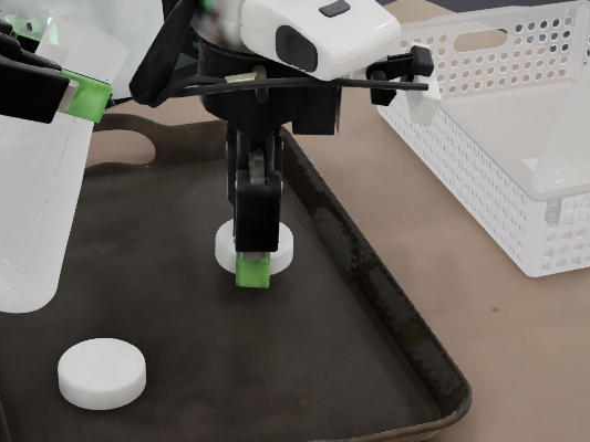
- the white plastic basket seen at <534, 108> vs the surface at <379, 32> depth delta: 39 cm.
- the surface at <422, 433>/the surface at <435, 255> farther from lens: The surface at <435, 255>.
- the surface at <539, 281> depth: 99 cm.
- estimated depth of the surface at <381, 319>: 93 cm.
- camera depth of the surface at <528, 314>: 95 cm.
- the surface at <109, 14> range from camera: 143 cm.
